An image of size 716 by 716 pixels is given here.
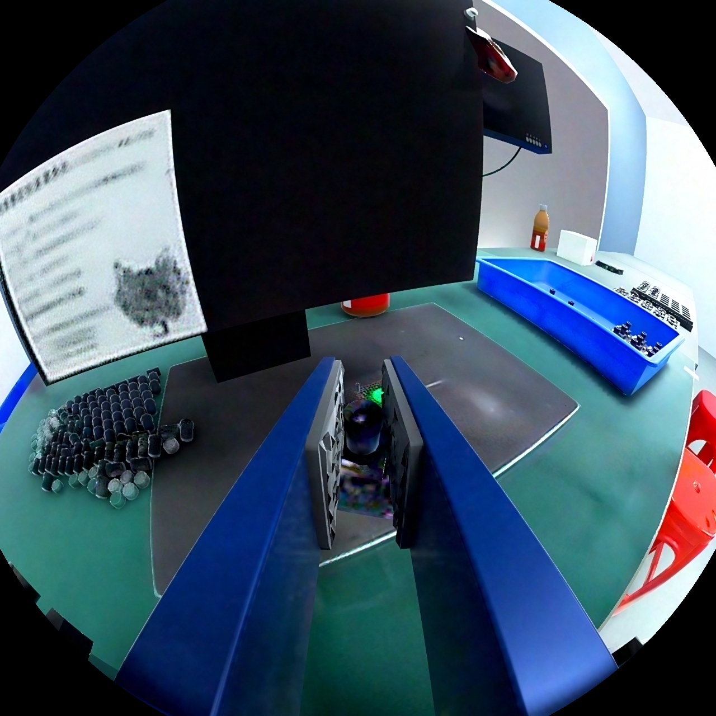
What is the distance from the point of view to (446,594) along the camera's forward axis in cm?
2.1

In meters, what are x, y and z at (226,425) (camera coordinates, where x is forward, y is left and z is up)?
(0.227, 0.118, -0.060)

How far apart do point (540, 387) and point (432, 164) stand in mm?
246

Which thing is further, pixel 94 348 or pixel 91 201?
pixel 94 348

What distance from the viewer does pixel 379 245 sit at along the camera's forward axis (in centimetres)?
13.3

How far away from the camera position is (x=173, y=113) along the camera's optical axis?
62mm

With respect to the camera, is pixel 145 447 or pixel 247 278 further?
pixel 145 447

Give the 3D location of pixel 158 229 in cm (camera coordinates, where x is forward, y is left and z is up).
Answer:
(8.4, 8.1, 5.2)

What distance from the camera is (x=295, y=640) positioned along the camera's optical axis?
0.068 ft

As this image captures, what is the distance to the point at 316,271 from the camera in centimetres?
12.7

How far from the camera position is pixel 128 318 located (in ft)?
0.31

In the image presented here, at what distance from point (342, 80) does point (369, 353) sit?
0.870 feet

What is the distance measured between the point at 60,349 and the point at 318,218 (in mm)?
143

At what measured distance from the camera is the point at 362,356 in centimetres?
31.1

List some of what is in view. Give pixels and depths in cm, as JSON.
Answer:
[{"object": "blue tray", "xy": [630, 364], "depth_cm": 21.8}, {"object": "drink bottle", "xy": [540, 245], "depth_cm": 89.2}]

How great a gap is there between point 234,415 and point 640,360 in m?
0.44

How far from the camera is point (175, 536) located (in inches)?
5.36

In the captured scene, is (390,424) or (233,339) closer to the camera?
(390,424)
